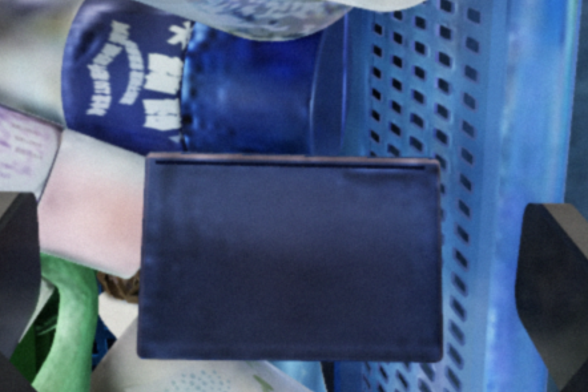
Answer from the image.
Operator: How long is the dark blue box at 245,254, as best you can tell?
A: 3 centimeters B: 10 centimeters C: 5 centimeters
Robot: C
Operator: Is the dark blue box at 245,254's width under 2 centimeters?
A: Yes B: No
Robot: B
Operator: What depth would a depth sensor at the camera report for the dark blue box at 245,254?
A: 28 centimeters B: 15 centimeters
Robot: B
